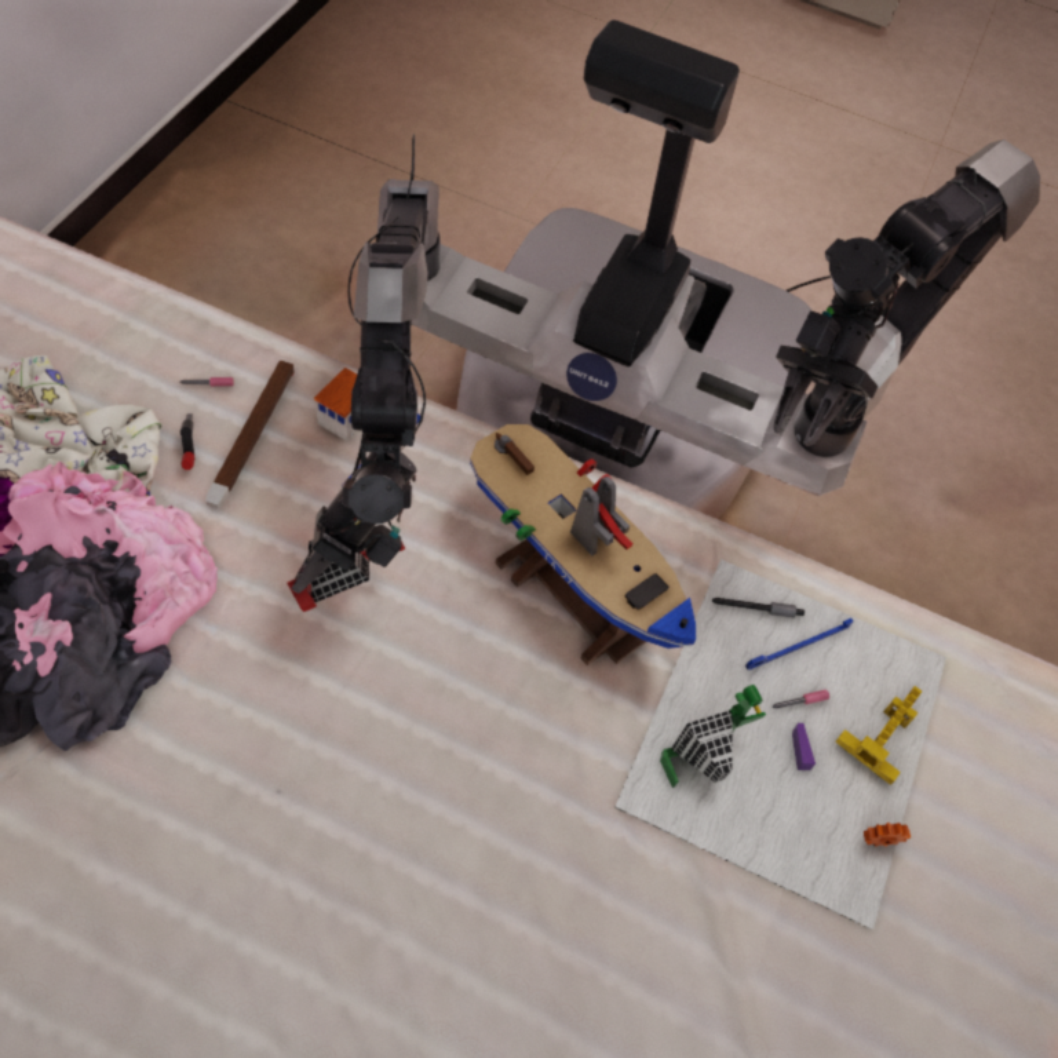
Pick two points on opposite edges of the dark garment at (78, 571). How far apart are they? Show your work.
True span: about 12.9 cm
Opposite edges: (38, 551), (133, 599)
Apparent span = sqrt((133 - 38)^2 + (599 - 551)^2) = 106 px
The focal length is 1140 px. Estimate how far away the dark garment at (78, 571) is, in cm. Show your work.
Distance = focal length * true span / apparent span = 1140 * 12.9 / 106 = 138.7 cm
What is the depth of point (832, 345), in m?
1.232
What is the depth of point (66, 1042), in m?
1.178
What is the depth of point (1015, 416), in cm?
236.4
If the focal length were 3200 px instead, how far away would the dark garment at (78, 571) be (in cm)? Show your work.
Distance = focal length * true span / apparent span = 3200 * 12.9 / 106 = 389.4 cm
